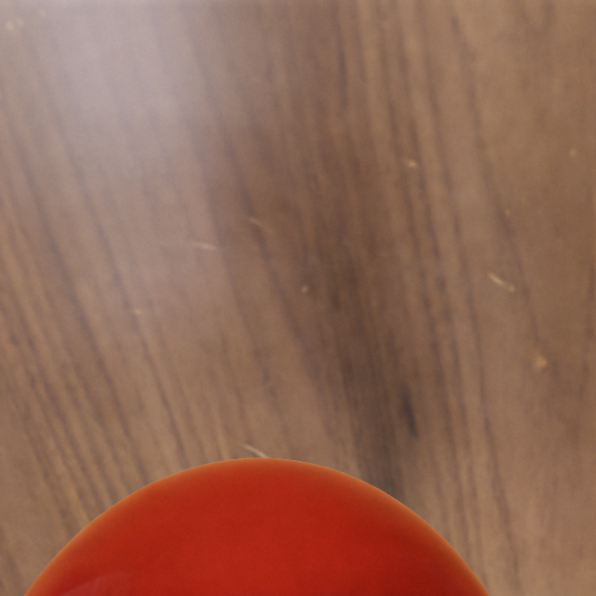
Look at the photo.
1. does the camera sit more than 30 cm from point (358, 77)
no
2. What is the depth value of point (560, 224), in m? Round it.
I'd say 0.19 m.
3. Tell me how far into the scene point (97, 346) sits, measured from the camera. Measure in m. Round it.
It's roughly 0.20 m from the lens.
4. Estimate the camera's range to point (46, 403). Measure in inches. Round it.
Point (46, 403) sits about 8 in away.
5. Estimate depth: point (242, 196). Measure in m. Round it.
0.18 m.
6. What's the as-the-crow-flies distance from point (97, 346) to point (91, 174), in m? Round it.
The distance is about 0.05 m.
